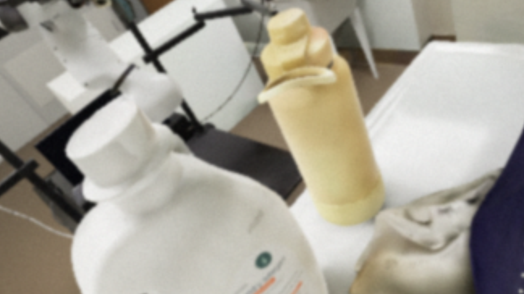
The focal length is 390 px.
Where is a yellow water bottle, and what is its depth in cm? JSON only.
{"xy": [350, 193], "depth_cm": 44.6}
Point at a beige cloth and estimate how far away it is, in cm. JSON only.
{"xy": [426, 233], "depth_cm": 39.3}
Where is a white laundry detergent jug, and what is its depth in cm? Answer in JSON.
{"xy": [223, 241], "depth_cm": 28.0}
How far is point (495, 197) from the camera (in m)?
0.363
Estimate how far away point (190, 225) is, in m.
0.274
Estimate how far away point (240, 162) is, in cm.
130.4
